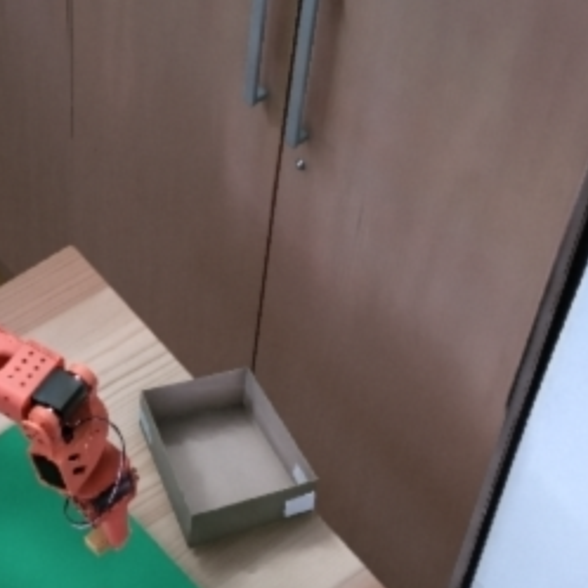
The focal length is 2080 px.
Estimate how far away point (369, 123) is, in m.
1.737
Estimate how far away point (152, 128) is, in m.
2.065
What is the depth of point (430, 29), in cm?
159.0
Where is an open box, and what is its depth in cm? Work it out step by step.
Location: (213, 466)
Edge pixels: (203, 378), (253, 528)
Apparent span = sqrt((253 - 203)^2 + (528 - 378)^2) = 158 px
True span: about 13.5 cm
Depth = focal length * true span / apparent span = 2080 * 13.5 / 158 = 177.7 cm
